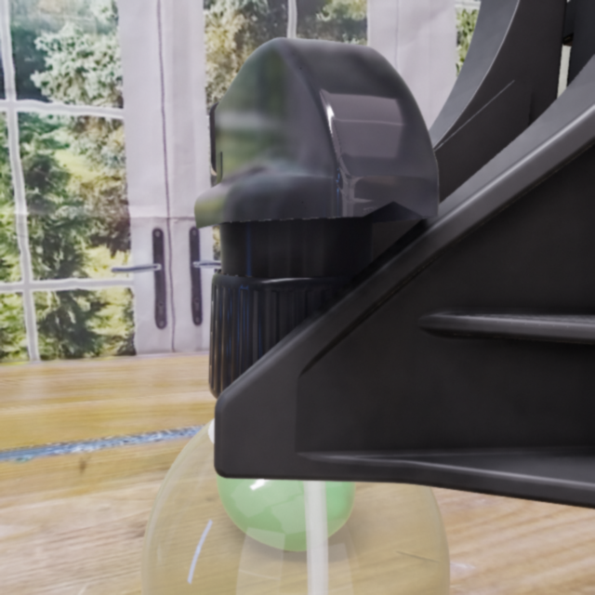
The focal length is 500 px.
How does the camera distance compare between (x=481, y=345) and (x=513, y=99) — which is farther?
(x=513, y=99)

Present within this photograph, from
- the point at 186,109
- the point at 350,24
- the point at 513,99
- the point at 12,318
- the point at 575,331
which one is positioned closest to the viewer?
the point at 575,331

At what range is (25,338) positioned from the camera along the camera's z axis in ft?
1.938

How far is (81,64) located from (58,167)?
12.0 centimetres

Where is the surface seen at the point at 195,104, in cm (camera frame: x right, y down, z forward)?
(-12.8, -24.3, 62.9)

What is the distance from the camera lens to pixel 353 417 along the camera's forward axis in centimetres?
7.2

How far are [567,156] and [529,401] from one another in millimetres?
36

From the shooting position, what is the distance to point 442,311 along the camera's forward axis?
71mm

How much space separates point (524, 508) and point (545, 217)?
28.8 centimetres

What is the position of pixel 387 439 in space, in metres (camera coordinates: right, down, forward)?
(0.013, 0.021, 0.073)

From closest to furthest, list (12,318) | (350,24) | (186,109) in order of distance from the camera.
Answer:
1. (12,318)
2. (186,109)
3. (350,24)

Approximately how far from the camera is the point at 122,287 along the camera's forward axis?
621 millimetres

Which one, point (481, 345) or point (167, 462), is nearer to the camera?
point (481, 345)

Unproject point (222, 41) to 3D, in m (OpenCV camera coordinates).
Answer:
(-0.094, -0.323, 0.631)

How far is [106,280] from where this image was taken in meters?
0.612

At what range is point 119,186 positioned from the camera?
605mm

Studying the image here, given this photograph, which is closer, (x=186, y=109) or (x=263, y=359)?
(x=263, y=359)

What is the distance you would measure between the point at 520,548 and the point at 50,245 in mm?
552

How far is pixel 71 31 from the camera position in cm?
56.3

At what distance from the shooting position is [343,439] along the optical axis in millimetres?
73

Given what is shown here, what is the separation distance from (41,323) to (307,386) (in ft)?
1.984

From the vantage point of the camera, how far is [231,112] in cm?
9.7
